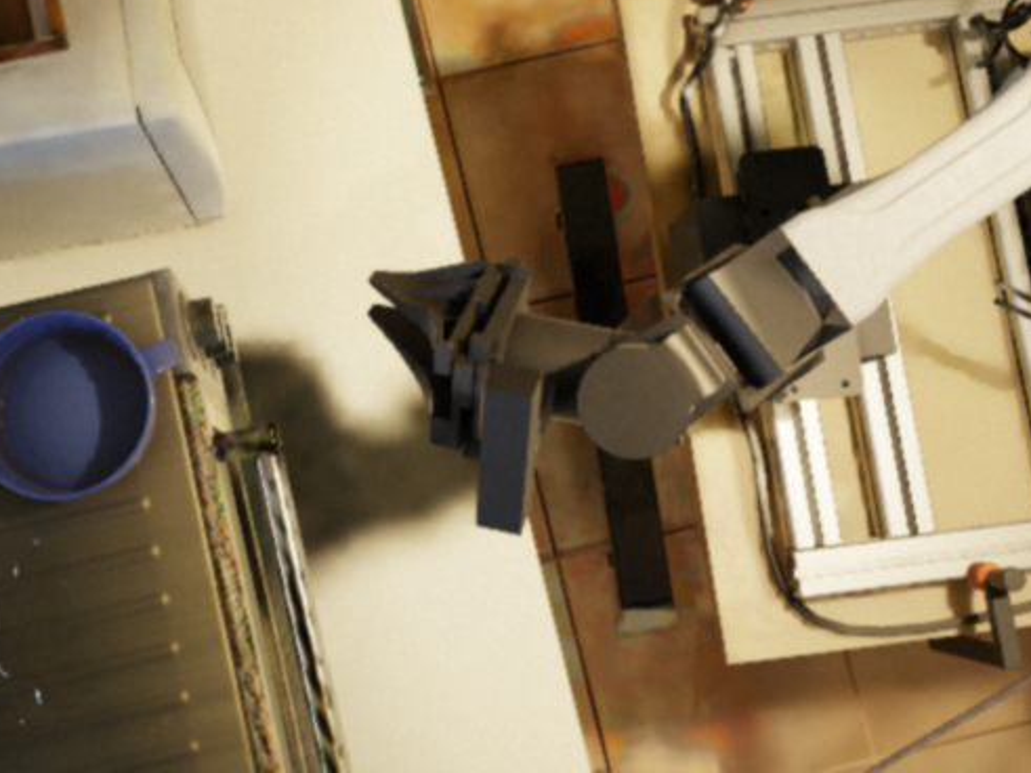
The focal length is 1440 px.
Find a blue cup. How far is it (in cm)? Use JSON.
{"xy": [40, 393], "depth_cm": 83.9}
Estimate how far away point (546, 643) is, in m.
1.084
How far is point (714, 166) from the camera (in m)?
1.307
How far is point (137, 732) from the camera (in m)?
0.828
